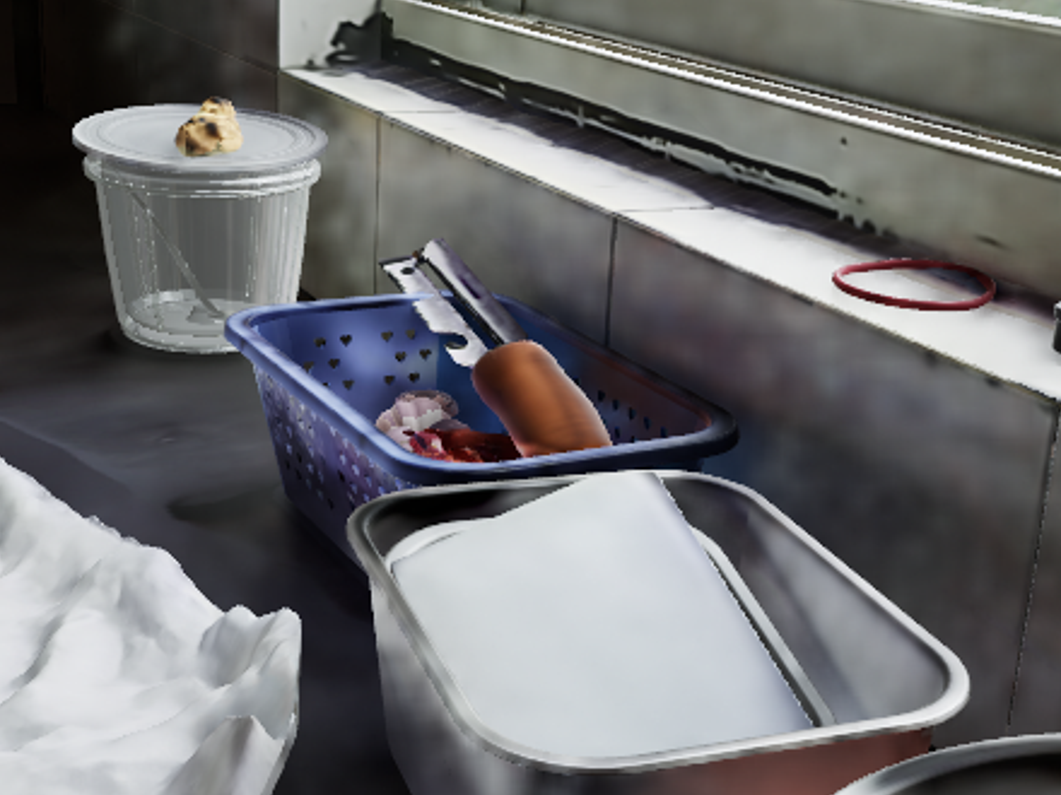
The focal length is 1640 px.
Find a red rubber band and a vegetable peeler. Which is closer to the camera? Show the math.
Red rubber band: at (842, 285), depth: about 42.2 cm
Vegetable peeler: at (517, 398), depth: about 47.1 cm
Depths: 42.2 < 47.1
Answer: red rubber band
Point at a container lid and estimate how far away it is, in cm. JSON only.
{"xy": [121, 136], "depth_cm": 65.1}
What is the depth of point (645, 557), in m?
0.371
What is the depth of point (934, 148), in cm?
44.9
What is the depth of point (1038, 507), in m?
0.358
